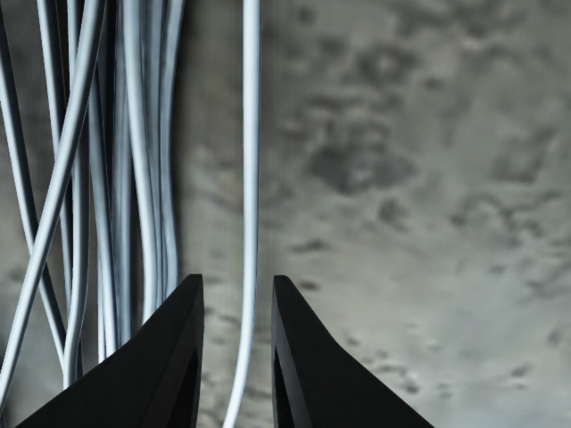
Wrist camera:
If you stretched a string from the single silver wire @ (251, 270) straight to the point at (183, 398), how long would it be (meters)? about 0.038 m
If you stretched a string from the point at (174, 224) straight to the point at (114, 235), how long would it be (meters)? about 0.016 m
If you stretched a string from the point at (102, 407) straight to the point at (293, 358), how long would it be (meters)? about 0.026 m
